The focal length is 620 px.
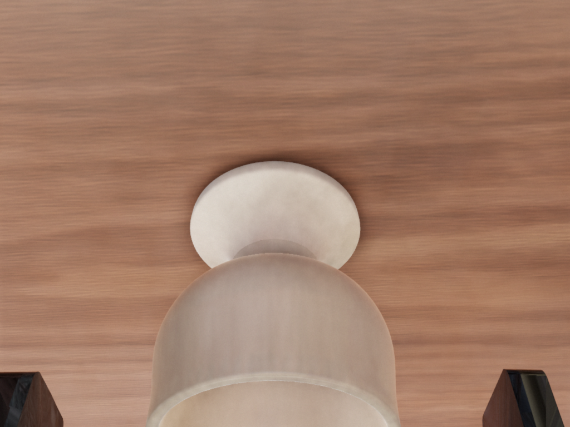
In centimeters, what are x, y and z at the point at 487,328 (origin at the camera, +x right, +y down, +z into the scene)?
(6.1, 3.4, 18.7)

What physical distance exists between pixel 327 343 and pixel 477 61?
64 millimetres

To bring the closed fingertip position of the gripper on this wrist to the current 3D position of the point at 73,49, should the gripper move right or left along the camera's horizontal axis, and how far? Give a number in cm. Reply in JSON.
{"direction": "left", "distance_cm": 3.9}

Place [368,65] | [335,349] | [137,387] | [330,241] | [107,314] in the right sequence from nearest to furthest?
[335,349], [368,65], [330,241], [107,314], [137,387]

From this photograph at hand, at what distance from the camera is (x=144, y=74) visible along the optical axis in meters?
0.127

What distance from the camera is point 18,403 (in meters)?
0.108

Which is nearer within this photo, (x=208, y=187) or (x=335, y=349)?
(x=335, y=349)

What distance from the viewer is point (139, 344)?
192 millimetres

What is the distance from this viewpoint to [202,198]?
0.472 feet

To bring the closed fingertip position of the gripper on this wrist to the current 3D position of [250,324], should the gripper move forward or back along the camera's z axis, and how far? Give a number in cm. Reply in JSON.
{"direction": "back", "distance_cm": 2.6}

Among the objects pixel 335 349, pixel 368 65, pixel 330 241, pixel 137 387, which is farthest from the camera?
pixel 137 387

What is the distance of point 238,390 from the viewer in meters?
0.135

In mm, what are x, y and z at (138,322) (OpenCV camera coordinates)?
(-43, 32, 184)

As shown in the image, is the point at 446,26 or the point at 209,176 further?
the point at 209,176

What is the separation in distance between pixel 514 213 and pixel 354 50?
0.062 m

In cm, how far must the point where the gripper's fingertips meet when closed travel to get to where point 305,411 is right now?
1.8

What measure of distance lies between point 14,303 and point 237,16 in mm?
110

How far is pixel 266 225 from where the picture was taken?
0.139 m

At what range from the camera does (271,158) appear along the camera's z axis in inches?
5.58

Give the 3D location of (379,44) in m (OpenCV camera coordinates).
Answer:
(0.018, -0.033, 0.122)

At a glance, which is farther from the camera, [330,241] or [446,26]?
[330,241]

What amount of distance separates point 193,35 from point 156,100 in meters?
0.017

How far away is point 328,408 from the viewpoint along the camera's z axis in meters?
0.132

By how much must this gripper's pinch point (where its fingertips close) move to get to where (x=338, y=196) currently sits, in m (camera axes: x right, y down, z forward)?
(0.014, -0.030, 0.012)

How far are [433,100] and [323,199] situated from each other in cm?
3.2

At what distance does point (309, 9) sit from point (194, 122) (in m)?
0.035

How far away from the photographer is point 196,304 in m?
0.112
